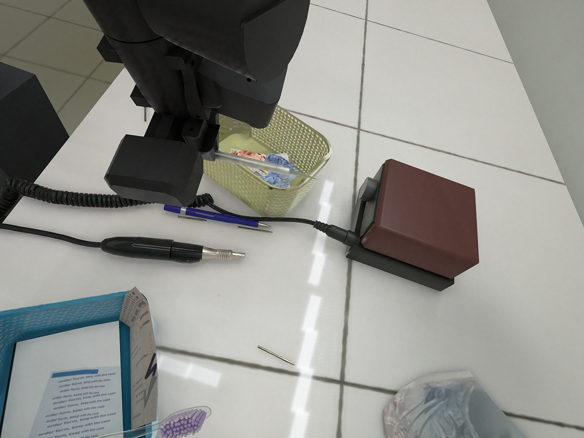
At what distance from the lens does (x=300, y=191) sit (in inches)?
16.57

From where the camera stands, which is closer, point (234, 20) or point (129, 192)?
point (234, 20)

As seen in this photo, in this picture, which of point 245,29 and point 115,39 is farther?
point 115,39

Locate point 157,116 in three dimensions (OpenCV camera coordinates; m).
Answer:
(-0.107, -0.081, 0.248)

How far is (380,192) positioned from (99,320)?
0.368 m

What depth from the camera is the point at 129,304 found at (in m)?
0.312

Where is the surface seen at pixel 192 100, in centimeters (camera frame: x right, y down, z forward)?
(-7.0, -8.3, 21.8)

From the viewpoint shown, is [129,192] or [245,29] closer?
[245,29]

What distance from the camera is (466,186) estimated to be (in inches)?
17.45

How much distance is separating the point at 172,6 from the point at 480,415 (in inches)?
18.42

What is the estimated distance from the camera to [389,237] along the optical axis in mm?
386

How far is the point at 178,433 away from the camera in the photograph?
236 mm

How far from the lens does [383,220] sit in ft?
1.256

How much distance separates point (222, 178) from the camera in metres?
0.448

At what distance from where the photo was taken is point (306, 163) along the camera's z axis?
1.644 feet

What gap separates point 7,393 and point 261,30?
393mm

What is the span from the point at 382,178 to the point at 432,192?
0.229 ft
